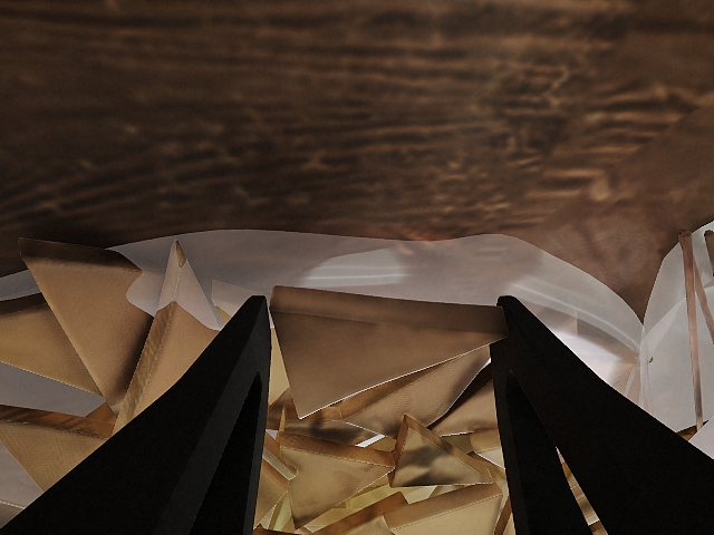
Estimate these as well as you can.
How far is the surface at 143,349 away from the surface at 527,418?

101 mm

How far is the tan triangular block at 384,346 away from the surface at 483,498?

110 mm

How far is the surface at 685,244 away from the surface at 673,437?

100 mm

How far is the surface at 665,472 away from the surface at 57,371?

155 mm

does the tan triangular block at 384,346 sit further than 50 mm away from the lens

Yep

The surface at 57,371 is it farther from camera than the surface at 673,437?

Yep

